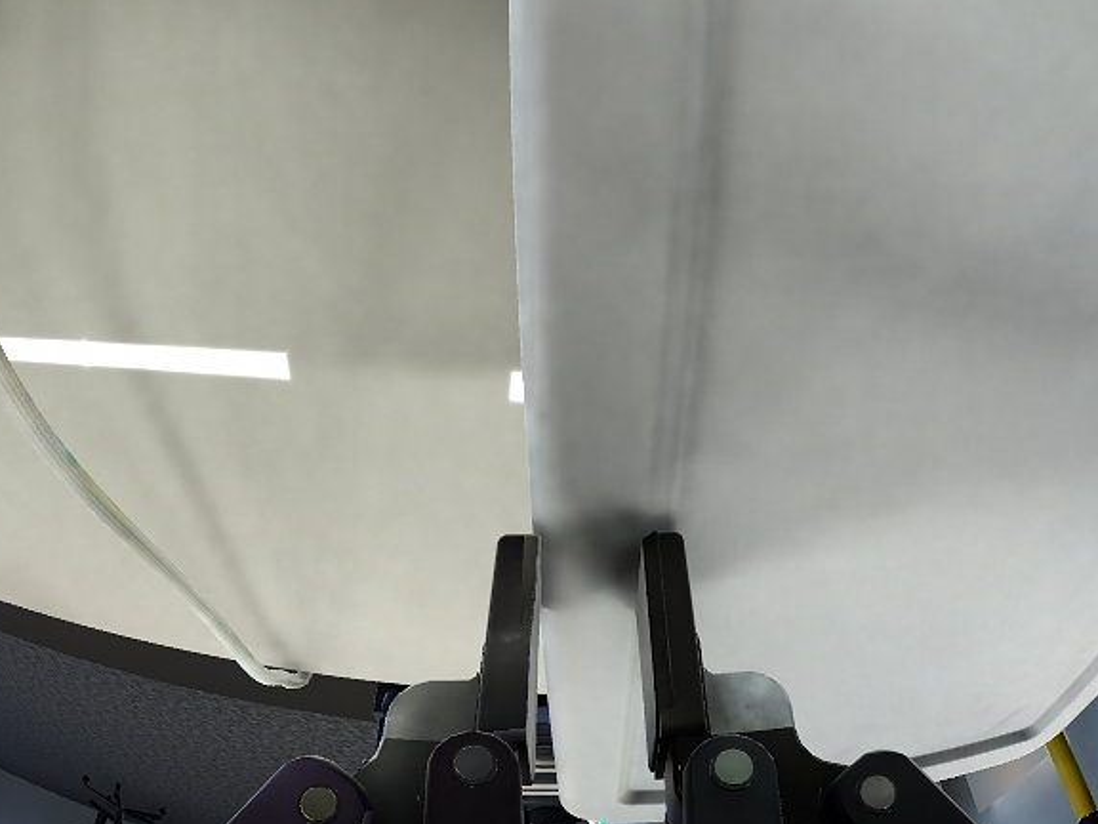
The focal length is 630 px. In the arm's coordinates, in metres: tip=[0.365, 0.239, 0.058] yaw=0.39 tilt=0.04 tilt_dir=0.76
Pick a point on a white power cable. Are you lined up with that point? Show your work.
White power cable: at (23, 414)
Spot straight below the gripper: (575, 260)
Offset right in the picture ≈ -0.188 m
Offset up in the picture ≈ -0.003 m
Picture right, in the arm's axes = (cos(yaw), sin(yaw)) = (cos(0.39), sin(0.39)) = (0.925, 0.380)
Picture up, in the arm's axes = (-sin(yaw), cos(yaw)) = (-0.380, 0.925)
Move = offset right × picture right + offset up × picture up = -0.188 × (0.925, 0.380) + (-0.003) × (-0.380, 0.925) = (-0.173, -0.074) m
Goal = tip + move = (0.365, 0.239) + (-0.173, -0.074) = (0.192, 0.165) m
Distance to move = √((-0.173)² + (-0.074)²) = 0.188 m
Lined up (within 0.02 m)? 0.188 ≥ 0.02, so no
